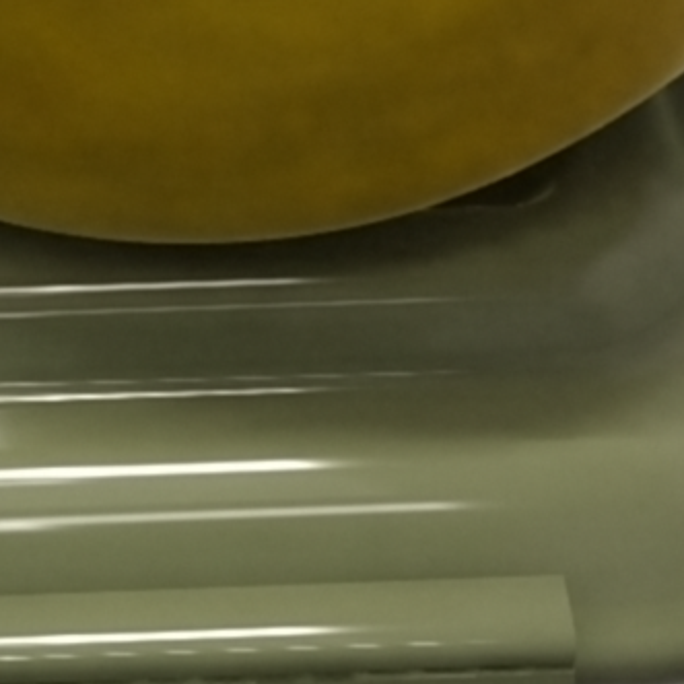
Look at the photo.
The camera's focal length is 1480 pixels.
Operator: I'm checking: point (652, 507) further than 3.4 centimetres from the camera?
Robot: Yes
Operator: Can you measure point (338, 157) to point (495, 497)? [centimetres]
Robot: Approximately 2.1 centimetres
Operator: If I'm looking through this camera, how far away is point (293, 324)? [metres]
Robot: Approximately 0.081 metres
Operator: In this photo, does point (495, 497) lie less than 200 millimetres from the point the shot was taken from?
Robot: Yes
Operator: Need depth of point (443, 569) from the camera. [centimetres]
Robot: Approximately 7.8 centimetres
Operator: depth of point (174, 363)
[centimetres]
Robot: Approximately 8.1 centimetres
